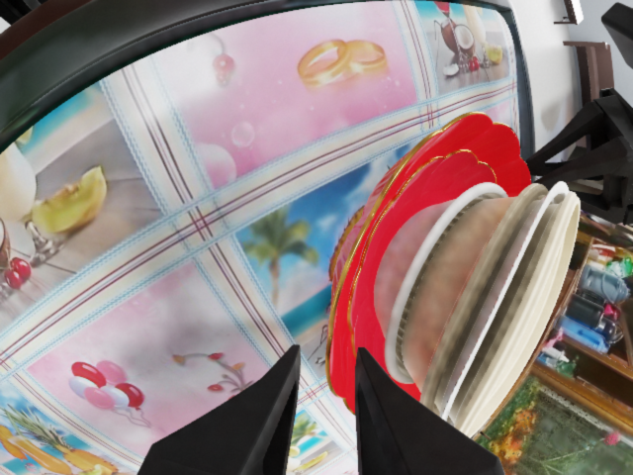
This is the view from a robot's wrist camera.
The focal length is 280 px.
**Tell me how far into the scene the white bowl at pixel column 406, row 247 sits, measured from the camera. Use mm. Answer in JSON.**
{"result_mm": 138}

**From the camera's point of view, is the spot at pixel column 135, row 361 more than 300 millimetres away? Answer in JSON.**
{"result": false}

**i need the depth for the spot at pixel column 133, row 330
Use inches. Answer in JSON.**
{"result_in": 4}

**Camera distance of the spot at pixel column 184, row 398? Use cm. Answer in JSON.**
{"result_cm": 14}

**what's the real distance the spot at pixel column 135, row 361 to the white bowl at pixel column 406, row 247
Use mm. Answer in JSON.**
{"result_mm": 153}

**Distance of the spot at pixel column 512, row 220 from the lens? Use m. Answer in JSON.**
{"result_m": 0.09}

